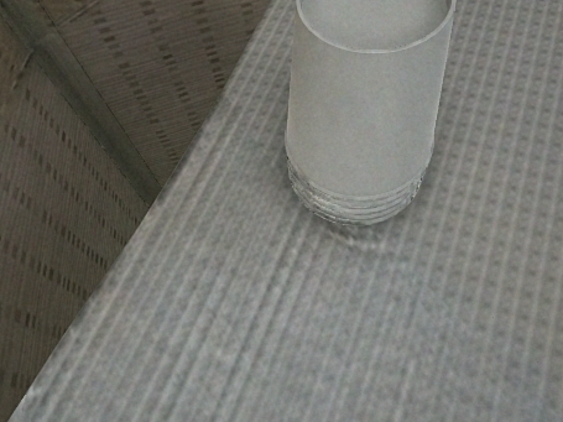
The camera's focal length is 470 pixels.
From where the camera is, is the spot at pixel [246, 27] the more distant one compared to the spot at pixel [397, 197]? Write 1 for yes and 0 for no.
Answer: 1
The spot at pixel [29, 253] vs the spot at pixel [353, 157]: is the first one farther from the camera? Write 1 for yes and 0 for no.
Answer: 1
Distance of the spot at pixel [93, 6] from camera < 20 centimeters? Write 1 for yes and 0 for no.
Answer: 0
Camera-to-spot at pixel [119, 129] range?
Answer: 69.9 centimeters.
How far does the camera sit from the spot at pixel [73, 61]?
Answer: 56.5 centimeters.
